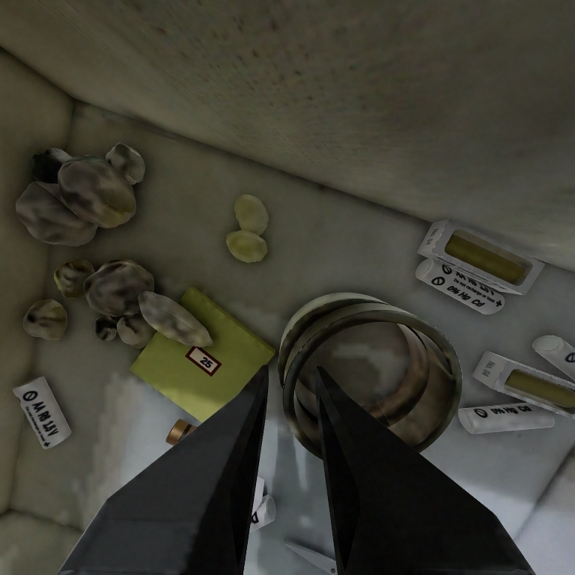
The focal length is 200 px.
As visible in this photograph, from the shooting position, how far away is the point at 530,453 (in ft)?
0.470

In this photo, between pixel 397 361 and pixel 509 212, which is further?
pixel 397 361

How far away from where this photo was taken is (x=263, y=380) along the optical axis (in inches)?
3.40

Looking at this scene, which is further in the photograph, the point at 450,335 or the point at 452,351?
the point at 450,335

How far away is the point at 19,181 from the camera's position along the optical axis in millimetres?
110

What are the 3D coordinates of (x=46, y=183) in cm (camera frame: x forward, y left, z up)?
(11.1, 13.7, 5.9)

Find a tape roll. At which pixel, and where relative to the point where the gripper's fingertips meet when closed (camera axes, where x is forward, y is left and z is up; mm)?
(419, 420), offset (1, -71, -26)

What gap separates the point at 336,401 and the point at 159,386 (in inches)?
5.13

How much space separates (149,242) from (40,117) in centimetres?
8.2

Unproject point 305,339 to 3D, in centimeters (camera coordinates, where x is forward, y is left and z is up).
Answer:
(10.1, -0.9, -2.7)

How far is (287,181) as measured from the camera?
123 mm

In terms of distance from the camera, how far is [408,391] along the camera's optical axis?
0.423 feet

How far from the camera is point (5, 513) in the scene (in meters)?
0.164

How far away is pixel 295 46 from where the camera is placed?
48mm

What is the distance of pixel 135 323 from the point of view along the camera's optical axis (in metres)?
0.128

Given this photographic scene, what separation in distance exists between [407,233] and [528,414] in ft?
0.457

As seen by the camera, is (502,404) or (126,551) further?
(502,404)

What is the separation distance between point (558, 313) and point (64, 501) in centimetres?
39.9

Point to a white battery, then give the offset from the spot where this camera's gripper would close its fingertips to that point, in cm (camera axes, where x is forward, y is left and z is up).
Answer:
(444, 275), offset (0.5, -8.8, 5.5)
